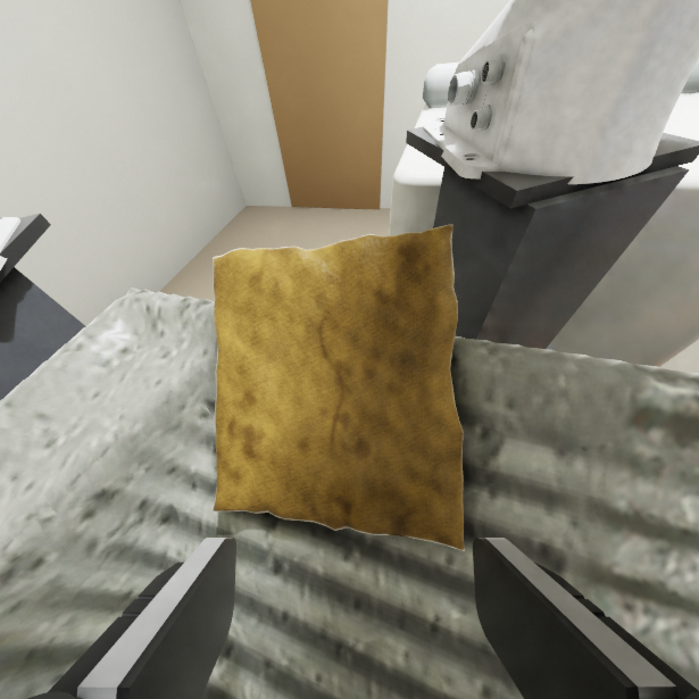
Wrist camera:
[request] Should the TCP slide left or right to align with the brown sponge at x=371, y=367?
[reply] Right
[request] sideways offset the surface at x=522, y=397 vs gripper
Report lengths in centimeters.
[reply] Right by 7.2 centimeters
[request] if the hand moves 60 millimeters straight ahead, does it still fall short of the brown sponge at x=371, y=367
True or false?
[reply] False
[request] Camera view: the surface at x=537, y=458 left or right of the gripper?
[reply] Right
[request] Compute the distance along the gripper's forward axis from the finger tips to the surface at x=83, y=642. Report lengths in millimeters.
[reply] 72 millimeters
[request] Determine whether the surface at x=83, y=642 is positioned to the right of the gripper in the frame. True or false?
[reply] False
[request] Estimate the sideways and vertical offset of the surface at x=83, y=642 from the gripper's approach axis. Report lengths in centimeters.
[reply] Left by 12.6 centimeters, then down by 7.5 centimeters
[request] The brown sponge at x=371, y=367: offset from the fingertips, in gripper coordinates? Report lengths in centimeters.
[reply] Right by 1.1 centimeters, then up by 5.7 centimeters, then forward by 4.3 centimeters
